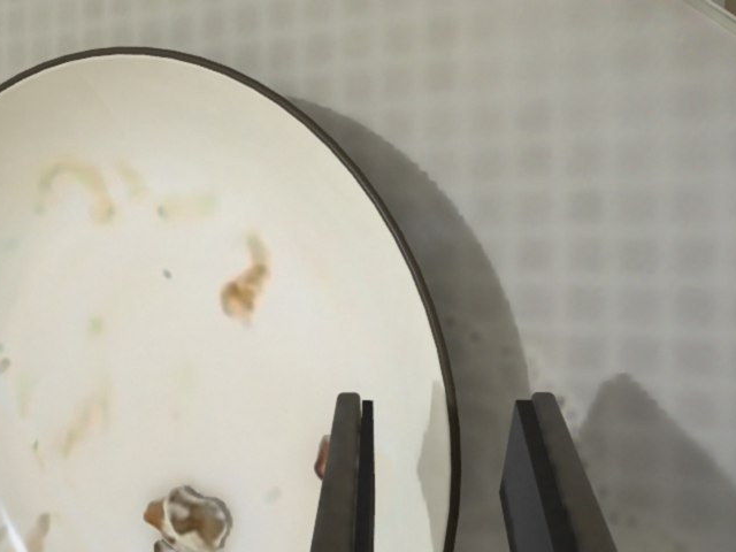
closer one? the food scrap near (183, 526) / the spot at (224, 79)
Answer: The spot at (224, 79).
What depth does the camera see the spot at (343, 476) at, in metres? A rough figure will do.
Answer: 0.09 m.
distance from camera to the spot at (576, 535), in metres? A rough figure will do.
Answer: 0.08 m.
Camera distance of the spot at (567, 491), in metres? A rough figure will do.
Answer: 0.09 m.
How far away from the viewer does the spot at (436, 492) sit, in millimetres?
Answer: 130 mm.
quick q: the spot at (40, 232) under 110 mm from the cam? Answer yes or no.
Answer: No.
